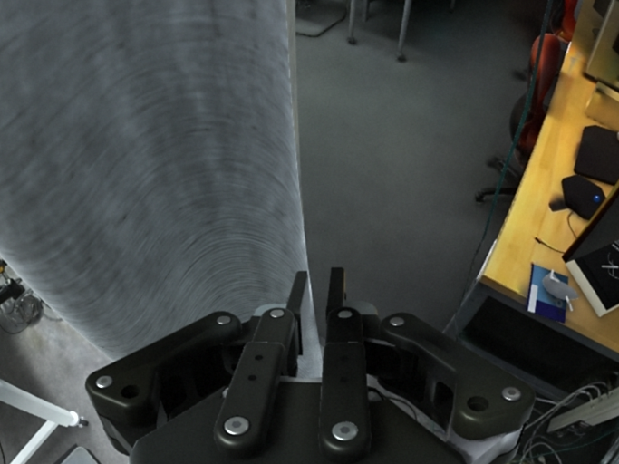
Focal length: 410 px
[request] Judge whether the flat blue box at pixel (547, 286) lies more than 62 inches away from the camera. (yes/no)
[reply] no
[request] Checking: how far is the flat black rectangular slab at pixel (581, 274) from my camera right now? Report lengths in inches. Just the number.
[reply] 43.5
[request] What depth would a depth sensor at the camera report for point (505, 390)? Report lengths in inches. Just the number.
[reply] 3.8
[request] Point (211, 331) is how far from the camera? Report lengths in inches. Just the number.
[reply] 5.2
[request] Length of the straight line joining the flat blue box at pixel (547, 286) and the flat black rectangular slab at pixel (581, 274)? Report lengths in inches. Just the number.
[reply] 5.5
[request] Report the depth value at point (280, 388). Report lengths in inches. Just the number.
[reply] 4.3
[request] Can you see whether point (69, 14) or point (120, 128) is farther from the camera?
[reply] point (120, 128)
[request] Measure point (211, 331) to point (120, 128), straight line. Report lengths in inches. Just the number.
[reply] 3.5
